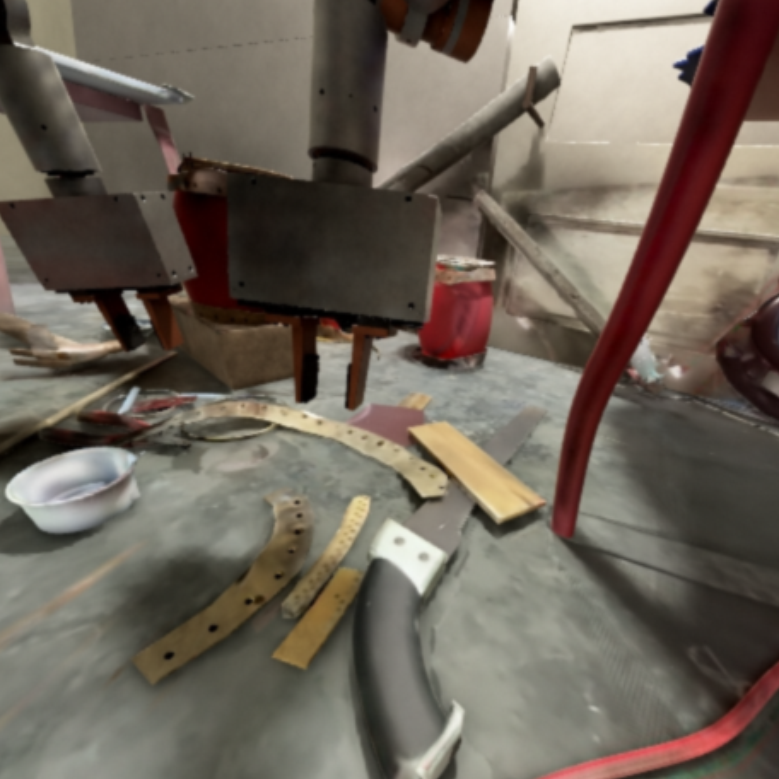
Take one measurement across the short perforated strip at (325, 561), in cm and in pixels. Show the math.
Real span ≈ 14.1 cm
Opposite edges: (287, 618), (369, 497)
Span in pixels = √((369 - 287)² + (618 - 497)²) = 146 px
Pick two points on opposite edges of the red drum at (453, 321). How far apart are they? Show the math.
Real span ≈ 26.1 cm
Opposite edges: (446, 368), (464, 258)
Span in pixels = √((464 - 446)² + (368 - 258)²) = 111 px
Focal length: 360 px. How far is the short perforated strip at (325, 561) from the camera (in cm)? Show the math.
Distance = focal length × real span / span in pixels = 360 × 14.1 / 146 = 34.8 cm
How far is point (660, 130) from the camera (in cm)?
77.6
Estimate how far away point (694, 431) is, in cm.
66.4
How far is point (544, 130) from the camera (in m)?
0.859
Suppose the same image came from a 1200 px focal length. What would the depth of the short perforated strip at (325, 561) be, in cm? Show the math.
Distance = focal length × real span / span in pixels = 1200 × 14.1 / 146 = 115.9 cm
